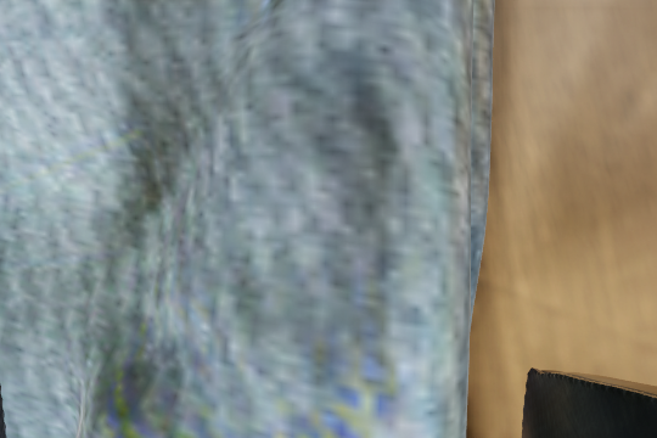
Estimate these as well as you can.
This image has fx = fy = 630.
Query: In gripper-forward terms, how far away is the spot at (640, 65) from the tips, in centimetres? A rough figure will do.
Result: ~3 centimetres
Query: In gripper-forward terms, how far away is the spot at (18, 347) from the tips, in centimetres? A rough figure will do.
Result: ~3 centimetres
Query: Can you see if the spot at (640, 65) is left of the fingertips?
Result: no
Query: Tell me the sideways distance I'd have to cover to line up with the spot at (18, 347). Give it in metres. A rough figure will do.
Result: left by 0.05 metres
